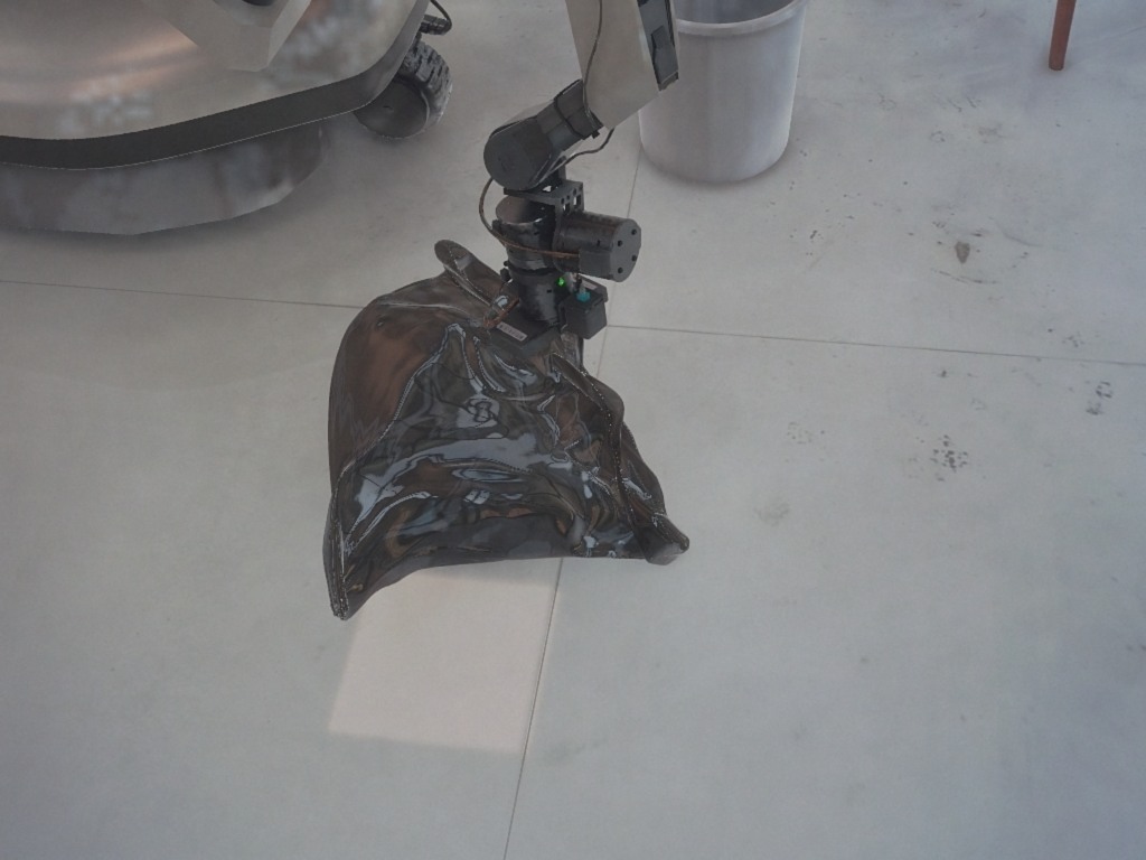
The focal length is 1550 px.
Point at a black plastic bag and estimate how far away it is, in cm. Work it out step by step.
Position in the image: (437, 455)
Edges: (452, 240), (507, 559)
Size in pixels = √((507 − 452)² + (559 − 240)²) = 324 px
True size ≈ 32.2 cm
Distance = focal length × true size ÷ size in pixels = 1550 × 32.2 ÷ 324 = 154.0 cm
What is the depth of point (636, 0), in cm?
122.1
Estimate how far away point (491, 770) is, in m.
1.389
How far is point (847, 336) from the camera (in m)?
1.721
